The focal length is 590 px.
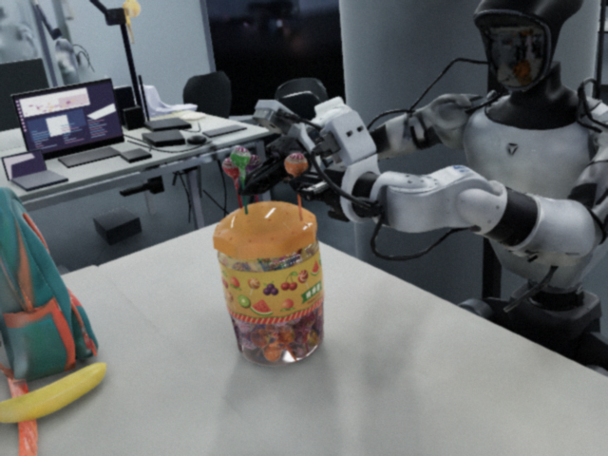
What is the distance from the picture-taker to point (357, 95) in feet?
7.63

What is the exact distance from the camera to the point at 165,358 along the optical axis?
906 millimetres

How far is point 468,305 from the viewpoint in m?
1.11

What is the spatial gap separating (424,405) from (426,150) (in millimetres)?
1522

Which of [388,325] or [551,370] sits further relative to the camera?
[388,325]

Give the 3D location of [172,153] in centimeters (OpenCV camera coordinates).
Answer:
(-51.3, -29.1, 228.4)

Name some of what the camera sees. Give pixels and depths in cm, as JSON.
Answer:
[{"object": "green lollipop", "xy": [237, 155], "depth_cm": 76.6}, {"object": "orange lollipop", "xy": [298, 162], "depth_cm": 71.2}, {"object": "yellow banana", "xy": [72, 386], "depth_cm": 81.3}, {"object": "jar", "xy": [294, 331], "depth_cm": 83.3}]

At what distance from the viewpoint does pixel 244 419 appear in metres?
0.76

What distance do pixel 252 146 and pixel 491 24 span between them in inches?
68.85

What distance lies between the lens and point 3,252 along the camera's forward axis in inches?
31.69

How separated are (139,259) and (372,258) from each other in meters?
1.45

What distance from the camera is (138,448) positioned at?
2.394ft

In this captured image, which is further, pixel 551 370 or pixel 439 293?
pixel 439 293

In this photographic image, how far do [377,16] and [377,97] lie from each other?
0.948 feet

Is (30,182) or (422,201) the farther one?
(30,182)

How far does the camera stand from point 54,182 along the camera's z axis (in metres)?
2.03

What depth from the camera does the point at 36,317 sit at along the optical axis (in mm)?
826

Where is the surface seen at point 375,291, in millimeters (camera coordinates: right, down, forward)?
(127, 112, 1038)
